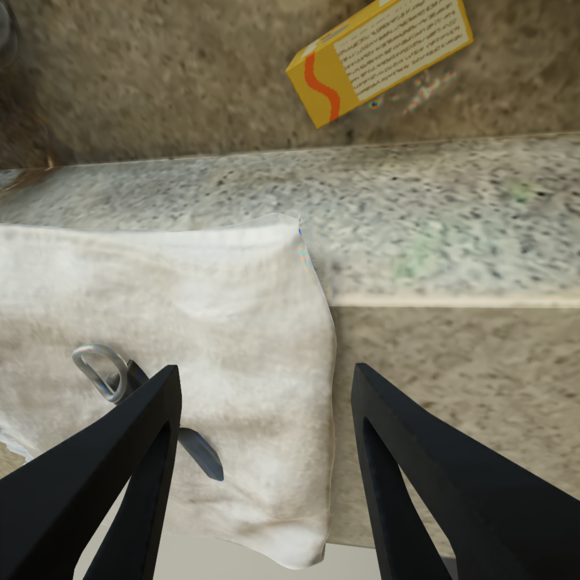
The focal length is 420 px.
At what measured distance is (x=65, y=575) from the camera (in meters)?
0.055

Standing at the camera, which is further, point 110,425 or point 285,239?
point 285,239

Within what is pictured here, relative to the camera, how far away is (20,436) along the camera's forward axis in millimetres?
240

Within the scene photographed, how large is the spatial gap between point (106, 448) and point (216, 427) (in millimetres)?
133

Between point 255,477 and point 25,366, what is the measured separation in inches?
4.70

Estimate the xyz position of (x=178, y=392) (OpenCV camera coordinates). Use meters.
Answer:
(-0.030, 0.028, 0.113)

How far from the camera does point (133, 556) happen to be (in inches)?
3.44

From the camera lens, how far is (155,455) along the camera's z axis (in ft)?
0.329

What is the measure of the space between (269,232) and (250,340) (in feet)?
0.131

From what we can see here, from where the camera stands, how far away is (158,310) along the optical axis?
0.161m

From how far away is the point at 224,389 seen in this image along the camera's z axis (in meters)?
0.169

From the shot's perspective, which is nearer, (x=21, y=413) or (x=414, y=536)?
(x=414, y=536)

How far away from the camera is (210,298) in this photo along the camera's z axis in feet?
0.494

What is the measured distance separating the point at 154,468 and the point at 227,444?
115mm

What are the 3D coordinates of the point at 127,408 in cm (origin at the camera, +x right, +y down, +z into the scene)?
(-3.3, 2.4, 8.4)

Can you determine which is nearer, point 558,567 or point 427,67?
point 558,567

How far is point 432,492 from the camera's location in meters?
0.067
